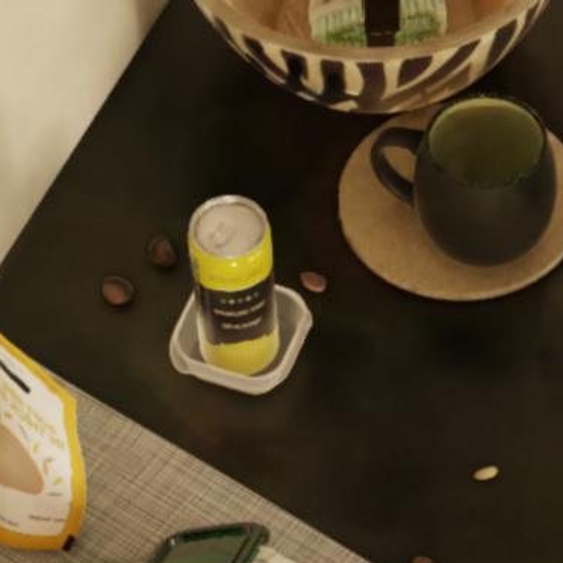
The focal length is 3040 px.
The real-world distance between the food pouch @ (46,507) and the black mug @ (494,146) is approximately 0.4 m.
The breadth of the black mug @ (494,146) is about 0.1 m.
